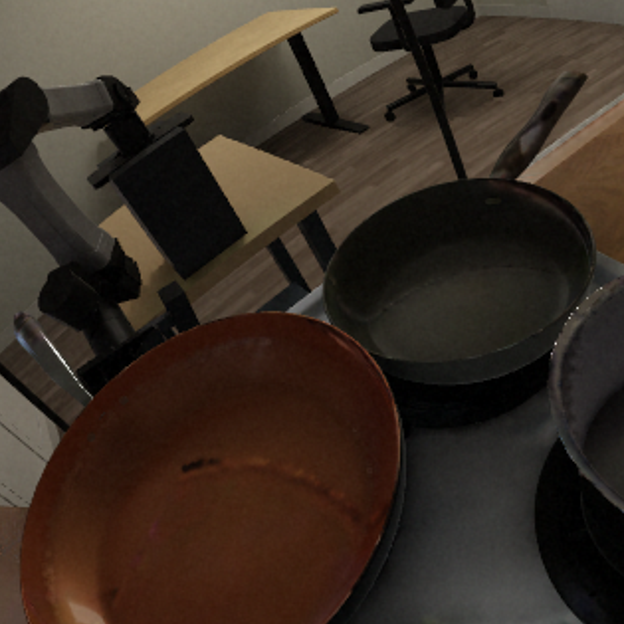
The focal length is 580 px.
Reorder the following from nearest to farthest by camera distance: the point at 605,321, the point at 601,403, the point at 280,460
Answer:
the point at 605,321
the point at 601,403
the point at 280,460

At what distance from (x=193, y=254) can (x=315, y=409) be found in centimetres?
64.0

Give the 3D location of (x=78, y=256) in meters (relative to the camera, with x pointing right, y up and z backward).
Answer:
(-0.281, 0.075, -0.669)

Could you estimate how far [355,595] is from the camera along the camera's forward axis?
0.843 ft

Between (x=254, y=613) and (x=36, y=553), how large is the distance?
7.20 inches

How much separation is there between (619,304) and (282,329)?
0.792 ft

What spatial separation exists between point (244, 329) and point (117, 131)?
23.40 inches

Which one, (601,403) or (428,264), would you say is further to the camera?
(428,264)

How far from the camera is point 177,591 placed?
0.351m

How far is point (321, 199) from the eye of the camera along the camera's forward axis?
1046 millimetres

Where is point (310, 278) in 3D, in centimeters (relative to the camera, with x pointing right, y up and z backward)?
(-0.8, 13.1, -225.5)

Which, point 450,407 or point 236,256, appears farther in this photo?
point 236,256

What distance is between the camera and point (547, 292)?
41.3cm

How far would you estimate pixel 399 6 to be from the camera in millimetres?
864

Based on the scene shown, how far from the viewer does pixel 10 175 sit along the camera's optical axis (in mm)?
577

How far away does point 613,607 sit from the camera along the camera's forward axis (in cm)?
25.8

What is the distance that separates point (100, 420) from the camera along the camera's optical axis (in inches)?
18.06
